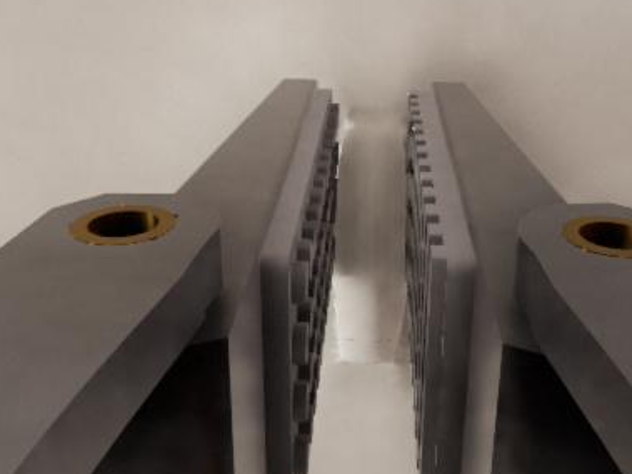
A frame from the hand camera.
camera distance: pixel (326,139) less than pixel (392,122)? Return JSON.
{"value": true}
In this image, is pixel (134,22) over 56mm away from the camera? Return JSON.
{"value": true}
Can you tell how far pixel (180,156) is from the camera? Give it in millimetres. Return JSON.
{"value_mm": 122}
